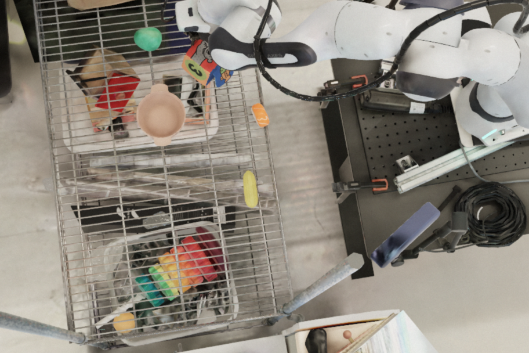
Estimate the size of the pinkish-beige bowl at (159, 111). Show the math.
Real size ≈ 12.3 cm
Edge pixels: (143, 97), (178, 132)
Size in the image = √((178 − 143)² + (132 − 97)²) = 49 px
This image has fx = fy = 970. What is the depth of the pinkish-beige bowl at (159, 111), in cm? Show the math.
Distance = focal length × real size / size in the image = 970 × 12.3 / 49 = 243.5 cm
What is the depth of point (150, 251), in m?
2.814
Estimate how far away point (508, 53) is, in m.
1.838
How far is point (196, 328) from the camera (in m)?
2.763
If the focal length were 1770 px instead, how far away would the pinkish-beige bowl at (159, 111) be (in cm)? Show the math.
Distance = focal length × real size / size in the image = 1770 × 12.3 / 49 = 444.3 cm
